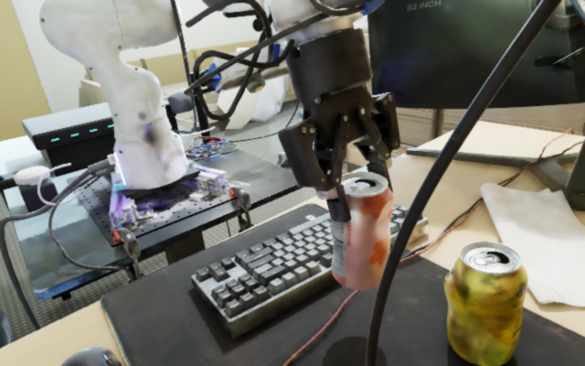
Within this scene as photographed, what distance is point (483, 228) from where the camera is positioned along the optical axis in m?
0.639

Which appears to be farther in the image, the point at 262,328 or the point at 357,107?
the point at 262,328

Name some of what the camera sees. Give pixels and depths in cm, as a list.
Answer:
- black desk lamp (406, 231): 19.9 cm
- yellow can (473, 301): 37.2 cm

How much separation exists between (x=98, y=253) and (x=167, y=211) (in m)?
0.166

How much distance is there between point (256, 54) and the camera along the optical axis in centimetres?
32.6

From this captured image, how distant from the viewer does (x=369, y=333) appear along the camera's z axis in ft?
0.786

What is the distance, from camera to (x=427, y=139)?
2.198 m

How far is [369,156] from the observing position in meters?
0.414

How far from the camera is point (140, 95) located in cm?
77.9

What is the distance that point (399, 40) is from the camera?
0.837 metres

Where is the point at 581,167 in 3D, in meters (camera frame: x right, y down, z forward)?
(0.464, -0.024, 0.625)

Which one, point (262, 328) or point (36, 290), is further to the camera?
point (36, 290)

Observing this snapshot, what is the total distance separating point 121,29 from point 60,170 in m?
0.574

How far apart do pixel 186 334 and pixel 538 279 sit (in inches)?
18.04

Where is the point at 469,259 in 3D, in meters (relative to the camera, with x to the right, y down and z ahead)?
(0.174, 0.075, 0.384)

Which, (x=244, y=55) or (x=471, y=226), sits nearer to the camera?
(x=244, y=55)

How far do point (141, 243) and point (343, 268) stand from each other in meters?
0.481

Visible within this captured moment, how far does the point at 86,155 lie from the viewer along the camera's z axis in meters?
1.145
